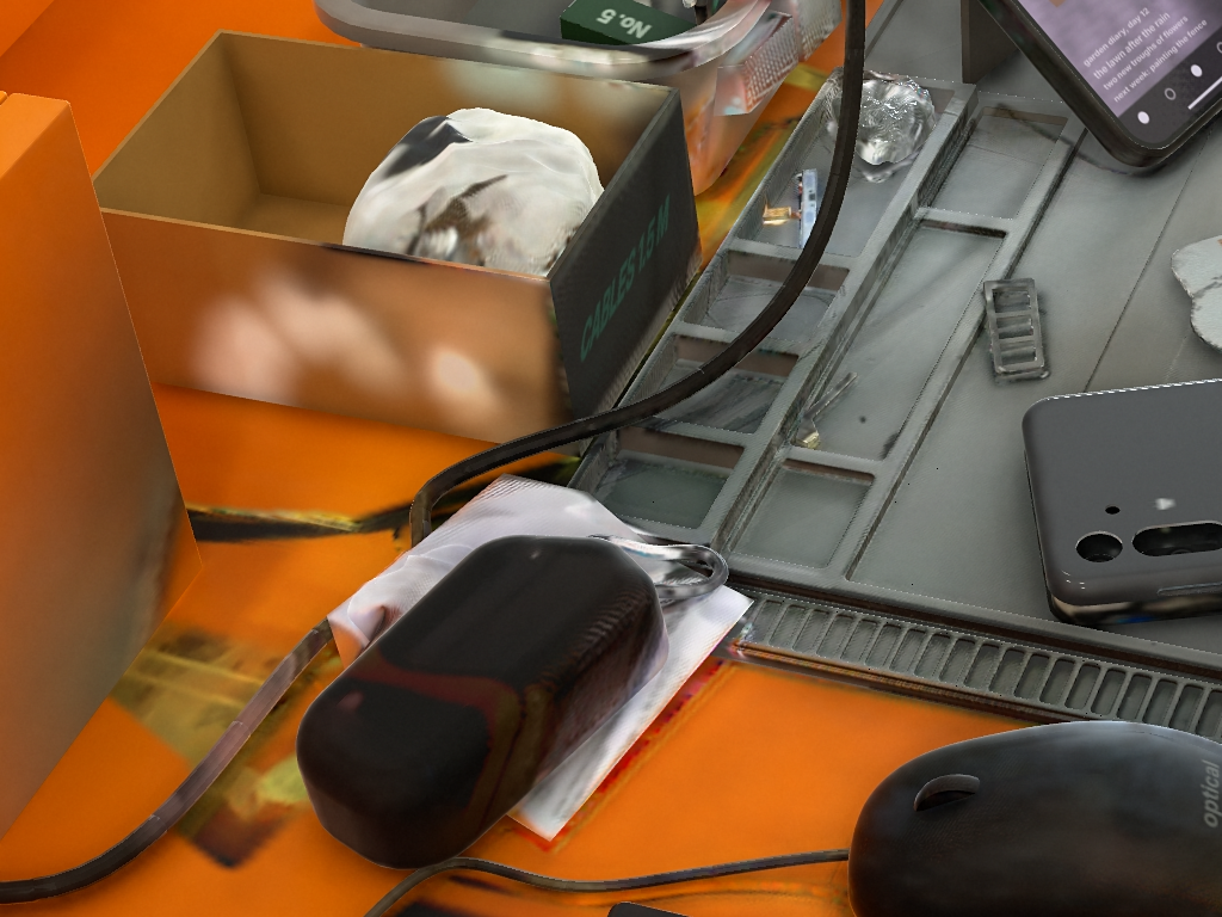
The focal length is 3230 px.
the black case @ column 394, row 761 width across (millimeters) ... 54
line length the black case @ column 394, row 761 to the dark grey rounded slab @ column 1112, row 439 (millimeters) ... 210
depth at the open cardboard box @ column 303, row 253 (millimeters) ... 883
